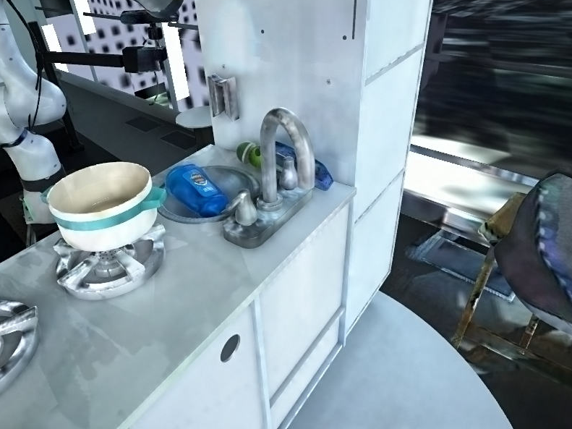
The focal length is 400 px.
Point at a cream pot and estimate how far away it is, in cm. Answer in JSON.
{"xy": [92, 218], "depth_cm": 43.8}
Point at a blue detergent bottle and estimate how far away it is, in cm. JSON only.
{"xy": [202, 194], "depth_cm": 59.7}
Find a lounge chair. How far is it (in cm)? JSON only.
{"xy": [550, 265], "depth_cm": 112.1}
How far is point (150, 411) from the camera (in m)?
0.370
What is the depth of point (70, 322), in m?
0.420
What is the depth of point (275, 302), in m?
0.514
